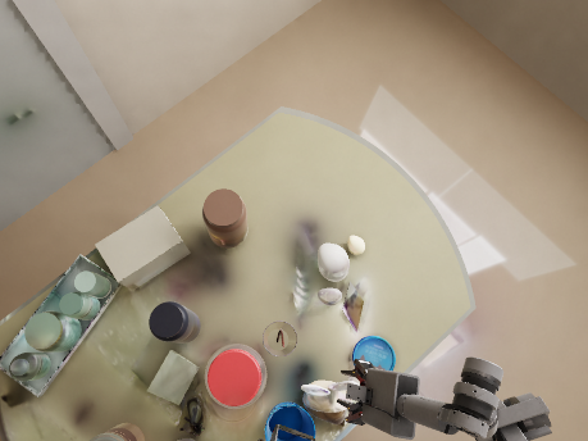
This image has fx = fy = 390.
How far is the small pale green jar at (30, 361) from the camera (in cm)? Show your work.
Real size ≈ 6.7 cm
Endpoints: (30, 352), (30, 380)
Size in the image = 380 - 352 = 28 px
Depth = focal length × real size / size in the image = 390 × 6.7 / 28 = 93.3 cm
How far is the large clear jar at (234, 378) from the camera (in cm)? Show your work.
Real size ≈ 12.0 cm
Endpoints: (234, 348), (234, 406)
Size in the image = 406 - 348 = 58 px
Depth = focal length × real size / size in the image = 390 × 12.0 / 58 = 80.7 cm
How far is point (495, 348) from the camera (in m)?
1.817
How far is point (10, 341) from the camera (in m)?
1.056
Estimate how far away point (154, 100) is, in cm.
199.0
